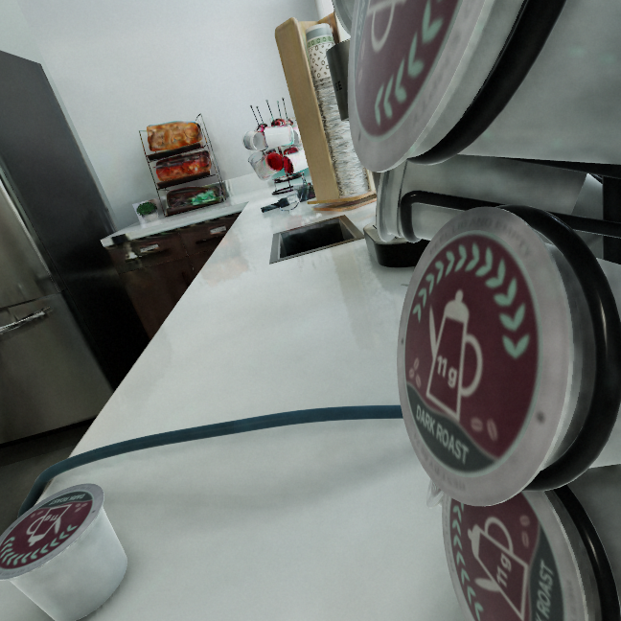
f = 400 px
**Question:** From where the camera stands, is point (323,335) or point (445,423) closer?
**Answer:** Point (445,423)

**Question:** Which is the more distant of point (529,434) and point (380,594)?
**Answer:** Point (380,594)

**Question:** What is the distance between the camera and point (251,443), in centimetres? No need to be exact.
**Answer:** 30 centimetres

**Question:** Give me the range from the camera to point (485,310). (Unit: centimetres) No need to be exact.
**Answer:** 6 centimetres

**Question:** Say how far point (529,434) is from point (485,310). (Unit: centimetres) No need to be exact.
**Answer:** 2 centimetres

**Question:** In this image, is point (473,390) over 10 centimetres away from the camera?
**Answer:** No

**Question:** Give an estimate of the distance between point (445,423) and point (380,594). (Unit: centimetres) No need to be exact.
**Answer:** 15 centimetres

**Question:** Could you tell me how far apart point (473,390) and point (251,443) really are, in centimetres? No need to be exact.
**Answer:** 26 centimetres

